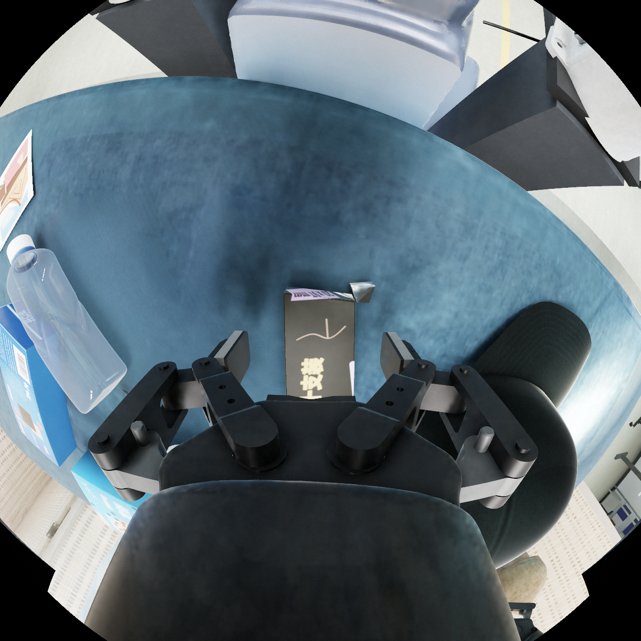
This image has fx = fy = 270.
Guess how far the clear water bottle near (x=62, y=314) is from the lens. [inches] 5.6 inches
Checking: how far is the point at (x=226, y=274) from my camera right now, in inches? 6.7 inches
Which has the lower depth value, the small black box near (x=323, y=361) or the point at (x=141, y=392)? The point at (x=141, y=392)
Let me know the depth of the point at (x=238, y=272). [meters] 0.169 meters
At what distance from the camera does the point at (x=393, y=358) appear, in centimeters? 12.6 centimeters
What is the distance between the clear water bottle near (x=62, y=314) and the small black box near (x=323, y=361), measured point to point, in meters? 0.213 meters
